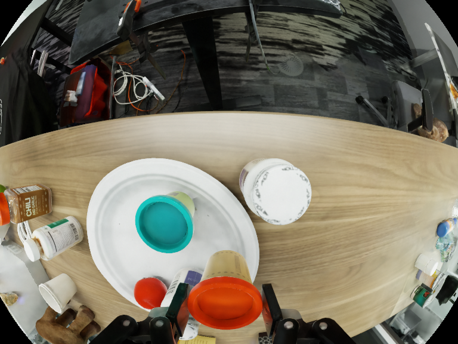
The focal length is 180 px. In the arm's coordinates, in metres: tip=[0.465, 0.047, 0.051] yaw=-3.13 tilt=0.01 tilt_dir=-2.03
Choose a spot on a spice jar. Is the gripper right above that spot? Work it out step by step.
Spice jar: at (34, 205)
Where the gripper would land: (226, 266)
Offset right in the picture ≈ -0.288 m
Offset up in the picture ≈ 0.035 m
Picture right, in the arm's axes = (cos(yaw), sin(yaw)) = (cos(-3.13), sin(-3.13)) = (-1.000, -0.012)
Picture up, in the arm's axes = (-sin(yaw), cos(yaw)) = (0.012, -1.000)
Move = offset right * picture right + offset up * picture up = -0.288 * (-1.000, -0.012) + 0.035 * (0.012, -1.000) = (0.288, -0.032) m
Target = tip + move = (0.465, 0.047) + (0.288, -0.032) = (0.753, 0.015) m
Length of the move = sqrt(0.288^2 + (-0.032)^2) = 0.290 m
Lined up (within 0.02 m)? 0.290 >= 0.02, so no
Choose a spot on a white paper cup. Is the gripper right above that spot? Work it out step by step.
White paper cup: at (62, 282)
Where the gripper would land: (226, 266)
Offset right in the picture ≈ -0.296 m
Offset up in the picture ≈ -0.116 m
Picture right, in the arm's axes = (cos(yaw), sin(yaw)) = (cos(-3.13), sin(-3.13)) = (-1.000, -0.012)
Picture up, in the arm's axes = (-sin(yaw), cos(yaw)) = (0.012, -1.000)
Move = offset right * picture right + offset up * picture up = -0.296 * (-1.000, -0.012) + (-0.116) * (0.012, -1.000) = (0.295, 0.120) m
Target = tip + move = (0.465, 0.047) + (0.295, 0.120) = (0.760, 0.167) m
Length of the move = sqrt(0.295^2 + 0.120^2) = 0.318 m
Lined up (within 0.02 m)? 0.318 >= 0.02, so no
